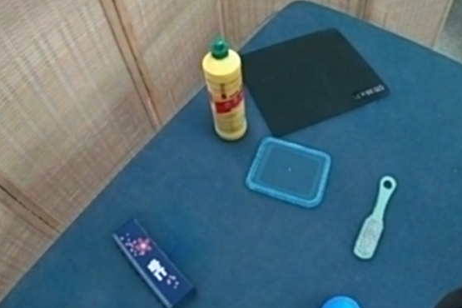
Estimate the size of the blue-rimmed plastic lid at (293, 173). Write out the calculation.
Actual size ≈ 13.8 cm
Edge pixels: (254, 161), (325, 183)
Size in the image = √((325 − 254)² + (183 − 161)²) = 74 px
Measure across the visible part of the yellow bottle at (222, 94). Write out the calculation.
Actual size ≈ 5.7 cm
Edge pixels: (209, 96), (242, 93)
Size in the image = √((242 − 209)² + (96 − 93)²) = 33 px
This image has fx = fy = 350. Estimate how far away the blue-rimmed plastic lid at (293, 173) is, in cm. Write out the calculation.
Distance from the camera = focal length × actual size / size in the image = 350 × 13.8 / 74 = 65.3 cm
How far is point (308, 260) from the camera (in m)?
0.52
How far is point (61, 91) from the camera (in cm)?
77.2
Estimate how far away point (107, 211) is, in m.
0.61
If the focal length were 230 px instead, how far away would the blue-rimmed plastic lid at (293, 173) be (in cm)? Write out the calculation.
Distance from the camera = focal length × actual size / size in the image = 230 × 13.8 / 74 = 42.9 cm
